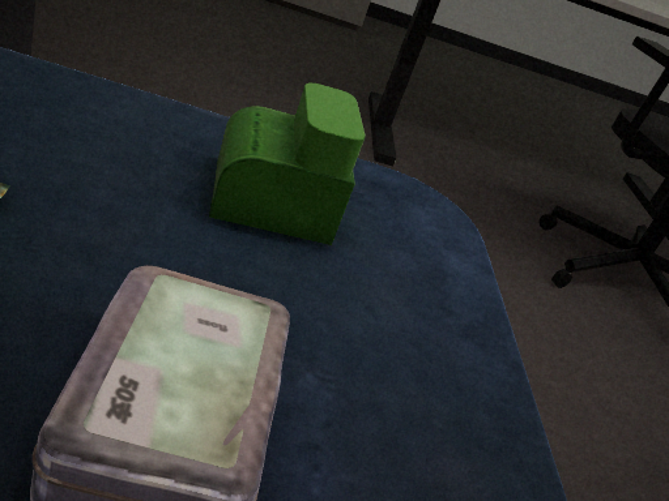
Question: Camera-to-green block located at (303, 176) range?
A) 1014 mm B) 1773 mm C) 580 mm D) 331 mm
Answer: D

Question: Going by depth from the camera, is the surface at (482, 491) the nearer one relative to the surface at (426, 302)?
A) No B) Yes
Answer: B

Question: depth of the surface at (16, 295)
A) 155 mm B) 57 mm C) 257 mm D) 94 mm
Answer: C

